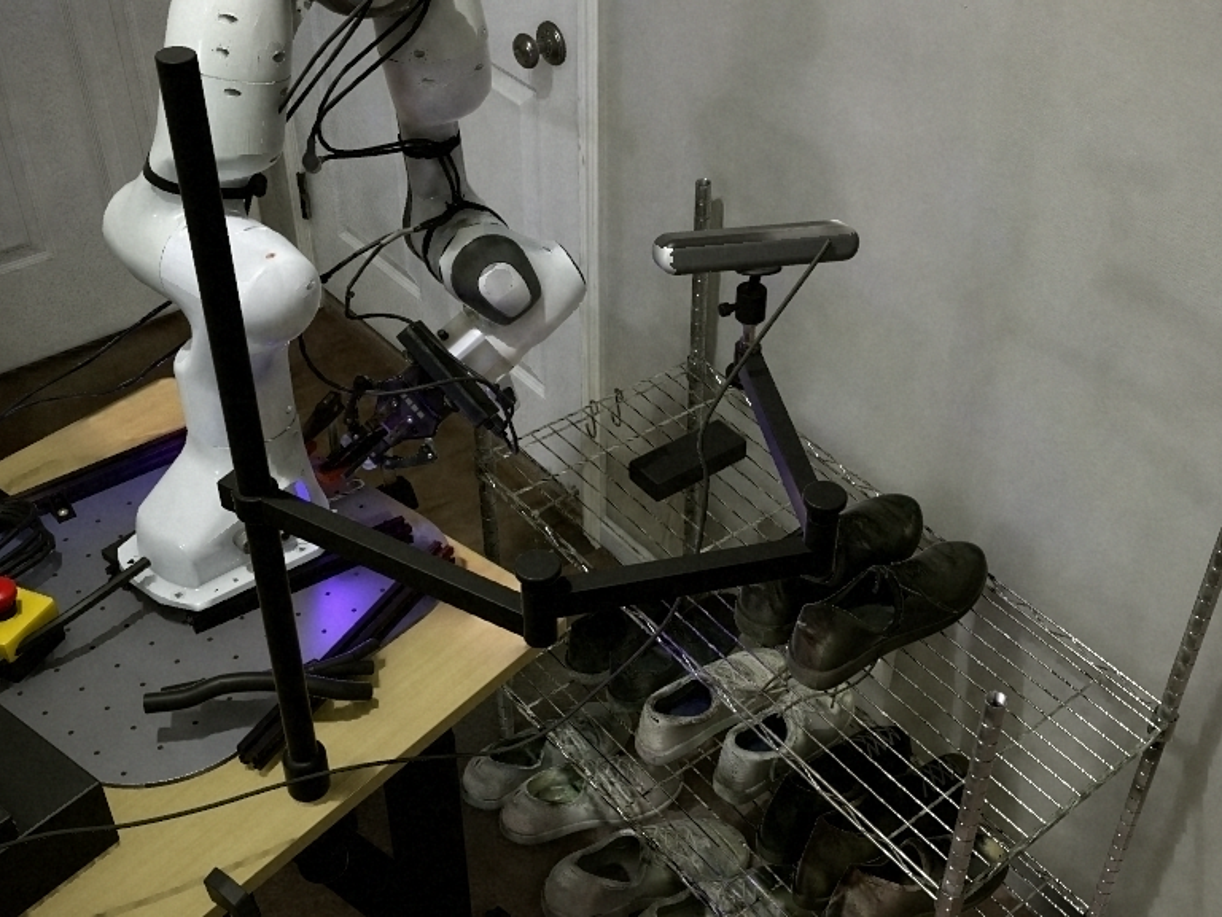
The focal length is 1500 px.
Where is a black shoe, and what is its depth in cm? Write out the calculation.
Pixel: (922, 591)
Edges: (850, 582), (890, 651)
Apparent size = sqrt((890 - 850)^2 + (651 - 582)^2) = 80 px
Physical size: about 9.8 cm
Depth = focal length * physical size / apparent size = 1500 * 9.8 / 80 = 183.8 cm
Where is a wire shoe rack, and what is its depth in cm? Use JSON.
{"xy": [963, 838], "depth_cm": 151.0}
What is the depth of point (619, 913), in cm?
217.1
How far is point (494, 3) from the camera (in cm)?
234.6
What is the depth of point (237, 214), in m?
1.435
